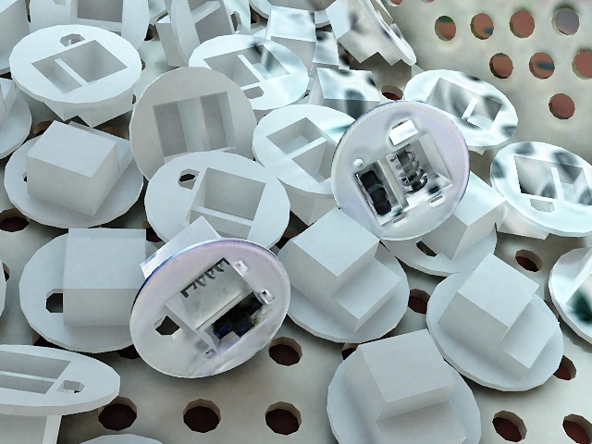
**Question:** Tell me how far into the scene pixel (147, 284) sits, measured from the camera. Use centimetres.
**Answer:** The depth is 14.1 centimetres.

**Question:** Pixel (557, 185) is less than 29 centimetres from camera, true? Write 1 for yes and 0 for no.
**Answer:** 1

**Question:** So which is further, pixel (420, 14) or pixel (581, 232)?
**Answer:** The more distant is pixel (420, 14).

